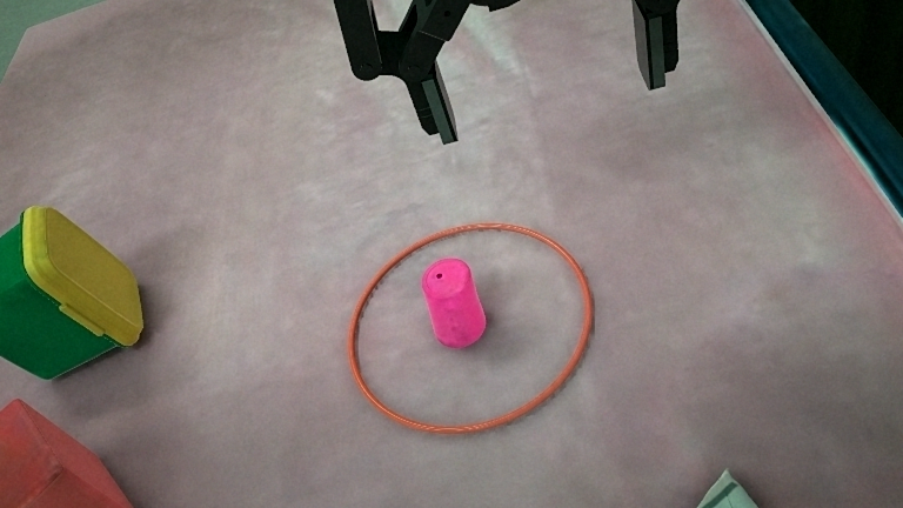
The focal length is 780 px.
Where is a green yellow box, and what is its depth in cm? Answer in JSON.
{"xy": [59, 328], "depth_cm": 47.1}
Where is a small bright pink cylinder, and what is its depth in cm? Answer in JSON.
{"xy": [442, 288], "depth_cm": 41.5}
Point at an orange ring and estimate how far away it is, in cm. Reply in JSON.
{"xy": [544, 396], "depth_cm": 40.3}
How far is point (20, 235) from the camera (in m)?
0.458
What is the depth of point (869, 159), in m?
0.453
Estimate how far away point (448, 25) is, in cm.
29.3
